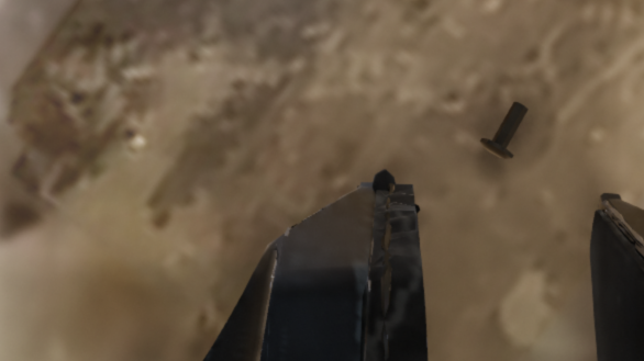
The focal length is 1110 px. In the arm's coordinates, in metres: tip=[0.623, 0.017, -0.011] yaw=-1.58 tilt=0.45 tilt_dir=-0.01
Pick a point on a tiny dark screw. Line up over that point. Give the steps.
Tiny dark screw: at (514, 115)
Going straight down, the gripper lands at: (474, 165)
Gap right in the picture ≈ 0.005 m
Gap up in the picture ≈ 0.006 m
Picture right, in the arm's axes = (cos(yaw), sin(yaw)) = (cos(-1.58), sin(-1.58)) = (-0.009, -1.000)
Picture up, in the arm's axes = (-sin(yaw), cos(yaw)) = (1.000, -0.009)
Move = gap right · picture right + gap up · picture up = 0.005 · (-0.009, -1.000) + 0.006 · (1.000, -0.009) = (0.006, -0.005) m
New position = tip + move = (0.623, 0.017) + (0.006, -0.005) = (0.629, 0.012) m
Distance to move = √(0.006² + (-0.005)²) = 0.008 m
Lined up before the move (within 0.02 m)? 0.008 < 0.02, so yes
